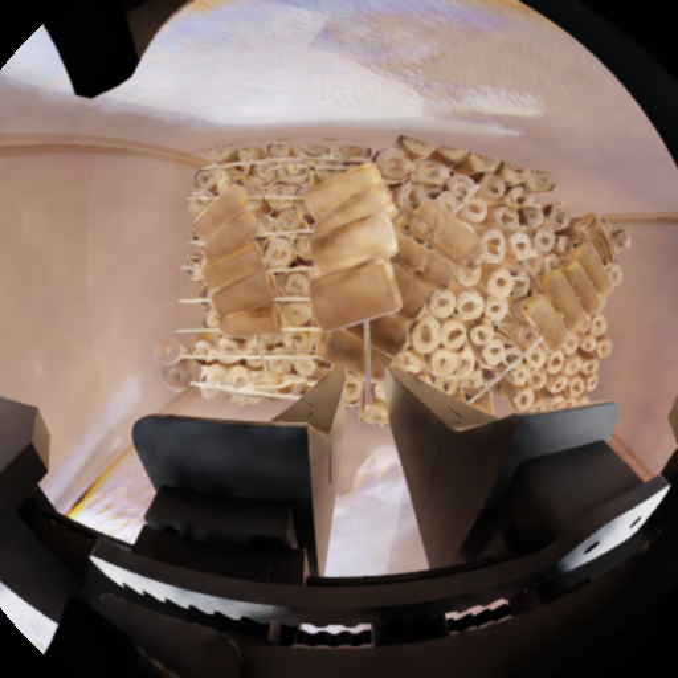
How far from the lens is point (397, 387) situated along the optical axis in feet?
0.300

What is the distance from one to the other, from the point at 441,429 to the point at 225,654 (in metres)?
0.060

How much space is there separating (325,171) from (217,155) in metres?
0.077

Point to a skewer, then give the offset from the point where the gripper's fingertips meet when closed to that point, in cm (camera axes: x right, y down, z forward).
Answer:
[355, 282], offset (-0.3, -3.9, 0.7)

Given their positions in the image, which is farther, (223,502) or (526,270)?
(526,270)

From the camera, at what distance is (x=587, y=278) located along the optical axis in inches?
5.82

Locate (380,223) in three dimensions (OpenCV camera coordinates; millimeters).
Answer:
(17, -49, 118)

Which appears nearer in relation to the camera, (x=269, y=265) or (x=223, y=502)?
(x=223, y=502)

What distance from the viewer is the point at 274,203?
0.173 metres

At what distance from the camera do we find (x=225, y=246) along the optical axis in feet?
0.540

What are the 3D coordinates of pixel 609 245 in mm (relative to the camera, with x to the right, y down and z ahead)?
(189, -65, 140)

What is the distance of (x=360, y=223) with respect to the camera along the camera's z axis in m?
0.122

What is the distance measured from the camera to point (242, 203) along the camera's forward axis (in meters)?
0.159

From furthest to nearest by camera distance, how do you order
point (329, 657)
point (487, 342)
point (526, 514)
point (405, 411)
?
point (487, 342), point (405, 411), point (526, 514), point (329, 657)

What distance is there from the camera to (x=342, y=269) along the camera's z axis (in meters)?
0.125

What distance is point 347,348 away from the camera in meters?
0.150

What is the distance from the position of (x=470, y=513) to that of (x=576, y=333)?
226 mm

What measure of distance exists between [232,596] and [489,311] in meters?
0.190
